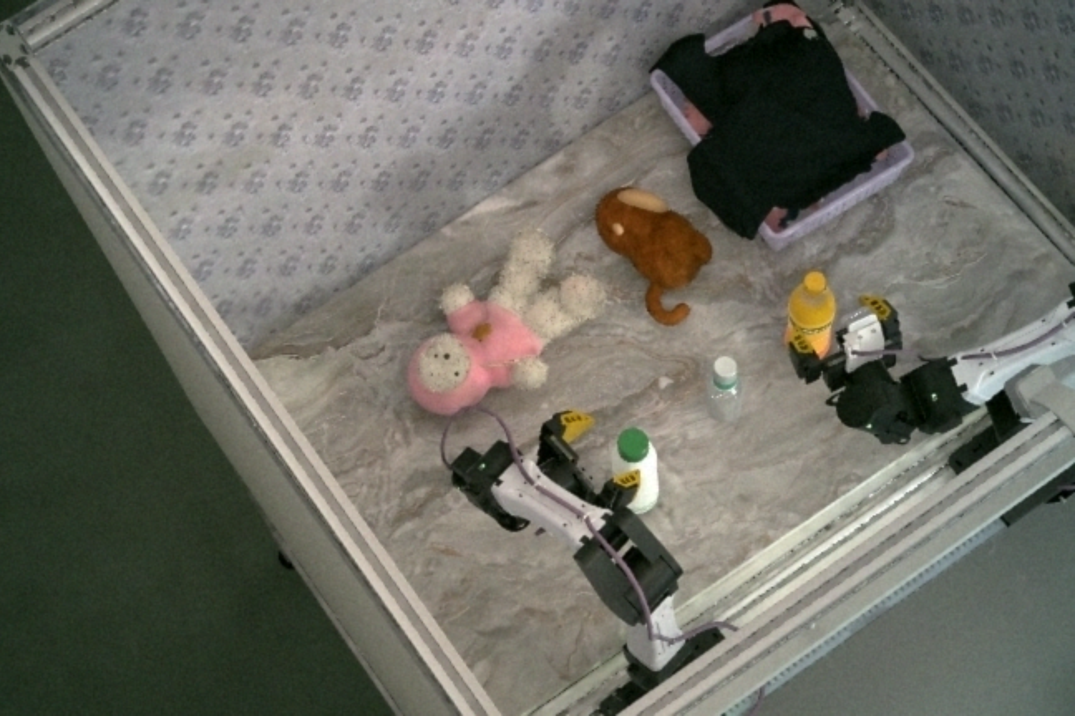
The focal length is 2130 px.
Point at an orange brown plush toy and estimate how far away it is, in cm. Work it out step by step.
Position in the image: (661, 232)
Opposite edges: (632, 265), (692, 225)
Span in pixels = √((692 − 632)² + (265 − 225)²) = 72 px
Actual span ≈ 10.8 cm
Distance = focal length × actual span ÷ span in pixels = 2130 × 10.8 ÷ 72 = 319.5 cm
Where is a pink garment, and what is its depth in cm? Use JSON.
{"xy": [765, 19], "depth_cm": 324.7}
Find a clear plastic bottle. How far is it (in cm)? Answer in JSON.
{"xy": [725, 403], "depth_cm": 301.7}
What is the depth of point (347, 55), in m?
2.748
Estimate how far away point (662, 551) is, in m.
2.578
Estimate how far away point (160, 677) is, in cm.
384.9
